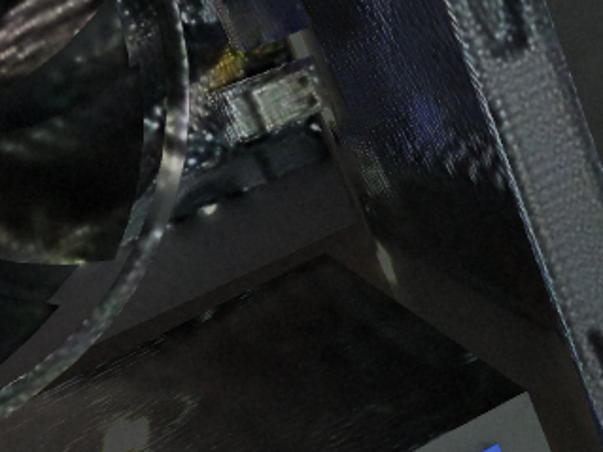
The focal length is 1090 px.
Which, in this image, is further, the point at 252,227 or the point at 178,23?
the point at 252,227

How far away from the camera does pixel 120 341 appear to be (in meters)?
0.327

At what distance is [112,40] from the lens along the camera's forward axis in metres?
0.167

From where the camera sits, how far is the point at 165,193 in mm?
147

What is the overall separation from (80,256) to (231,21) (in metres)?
0.143

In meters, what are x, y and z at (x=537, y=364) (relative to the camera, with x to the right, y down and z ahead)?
(0.050, 0.029, 0.230)

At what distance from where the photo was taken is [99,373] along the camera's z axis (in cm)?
31.9

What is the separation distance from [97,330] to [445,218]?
11.8 cm

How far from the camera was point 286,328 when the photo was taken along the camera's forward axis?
28.5 centimetres

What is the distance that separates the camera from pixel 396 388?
0.721 feet

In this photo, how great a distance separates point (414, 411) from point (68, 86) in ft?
0.294

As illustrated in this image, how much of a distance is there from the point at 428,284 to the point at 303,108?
6.0cm

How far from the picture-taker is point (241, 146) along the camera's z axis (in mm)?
318

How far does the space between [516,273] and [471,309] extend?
1.84 inches

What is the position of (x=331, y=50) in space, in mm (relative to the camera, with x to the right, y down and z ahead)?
(8, -45, 278)

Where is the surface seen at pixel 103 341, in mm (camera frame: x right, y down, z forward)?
(-60, 35, 326)

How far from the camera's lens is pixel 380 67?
243mm

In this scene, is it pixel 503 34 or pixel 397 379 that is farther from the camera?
pixel 397 379

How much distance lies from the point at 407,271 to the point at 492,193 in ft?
0.339

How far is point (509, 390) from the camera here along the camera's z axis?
198 millimetres

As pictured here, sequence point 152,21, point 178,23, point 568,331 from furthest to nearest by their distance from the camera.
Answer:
point 152,21 > point 568,331 > point 178,23

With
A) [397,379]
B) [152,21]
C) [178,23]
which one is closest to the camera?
[178,23]
